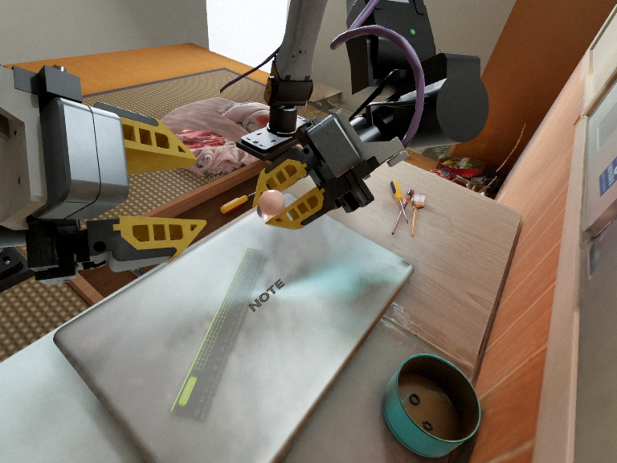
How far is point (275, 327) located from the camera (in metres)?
0.351

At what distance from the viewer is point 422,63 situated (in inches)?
10.88

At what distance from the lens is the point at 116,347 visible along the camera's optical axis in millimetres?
312

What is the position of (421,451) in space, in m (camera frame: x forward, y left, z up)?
(0.291, -0.102, -0.199)

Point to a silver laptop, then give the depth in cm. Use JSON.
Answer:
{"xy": [299, 309], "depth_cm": 37.2}

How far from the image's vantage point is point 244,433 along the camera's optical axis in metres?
0.273

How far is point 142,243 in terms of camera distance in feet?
0.636

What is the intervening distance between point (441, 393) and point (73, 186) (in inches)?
14.62

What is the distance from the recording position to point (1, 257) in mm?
376

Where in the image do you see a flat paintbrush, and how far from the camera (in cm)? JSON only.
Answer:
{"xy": [418, 197], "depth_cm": 62.1}

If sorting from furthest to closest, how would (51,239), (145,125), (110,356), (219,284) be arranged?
(219,284)
(110,356)
(145,125)
(51,239)

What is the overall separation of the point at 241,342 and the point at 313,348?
0.249 feet

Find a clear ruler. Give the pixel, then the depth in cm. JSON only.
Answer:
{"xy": [210, 370], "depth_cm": 30.7}

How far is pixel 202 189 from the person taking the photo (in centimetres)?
59.8

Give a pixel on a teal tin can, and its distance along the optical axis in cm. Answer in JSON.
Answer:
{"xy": [439, 385], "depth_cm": 34.5}

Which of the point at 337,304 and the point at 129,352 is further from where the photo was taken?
the point at 337,304

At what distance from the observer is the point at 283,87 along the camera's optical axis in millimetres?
609

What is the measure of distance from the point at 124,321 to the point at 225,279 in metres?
0.112

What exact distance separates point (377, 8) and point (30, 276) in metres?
0.488

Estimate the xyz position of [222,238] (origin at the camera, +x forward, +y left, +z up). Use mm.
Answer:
(442, 119, -9)

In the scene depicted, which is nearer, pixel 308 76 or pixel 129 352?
pixel 129 352
